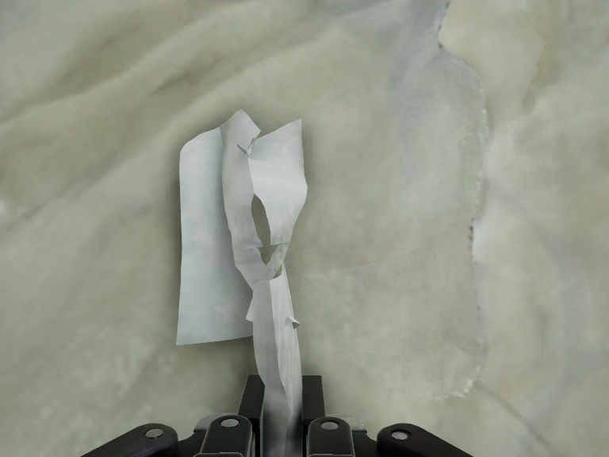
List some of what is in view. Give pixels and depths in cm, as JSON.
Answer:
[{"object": "white napkin", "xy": [235, 162], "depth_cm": 17.0}]

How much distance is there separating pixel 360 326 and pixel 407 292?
0.072ft

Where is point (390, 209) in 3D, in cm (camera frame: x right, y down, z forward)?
(3.0, -0.7, 19.3)

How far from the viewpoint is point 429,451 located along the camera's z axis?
0.135 metres

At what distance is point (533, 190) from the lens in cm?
20.4

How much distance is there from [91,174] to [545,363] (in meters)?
0.187

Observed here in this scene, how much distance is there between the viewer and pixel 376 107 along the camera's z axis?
7.53 inches

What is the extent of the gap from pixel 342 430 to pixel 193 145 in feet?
0.341

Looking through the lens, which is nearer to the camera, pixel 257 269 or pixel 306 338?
pixel 257 269

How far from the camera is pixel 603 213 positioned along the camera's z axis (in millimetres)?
202

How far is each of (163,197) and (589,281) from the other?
6.31 inches

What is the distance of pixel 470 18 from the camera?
0.198 m

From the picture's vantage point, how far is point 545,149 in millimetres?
203

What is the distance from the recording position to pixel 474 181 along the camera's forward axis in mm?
205

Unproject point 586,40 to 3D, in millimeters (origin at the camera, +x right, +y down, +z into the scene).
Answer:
(108, -72, 210)

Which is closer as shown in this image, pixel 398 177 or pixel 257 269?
pixel 257 269

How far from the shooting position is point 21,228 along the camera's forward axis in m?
0.213
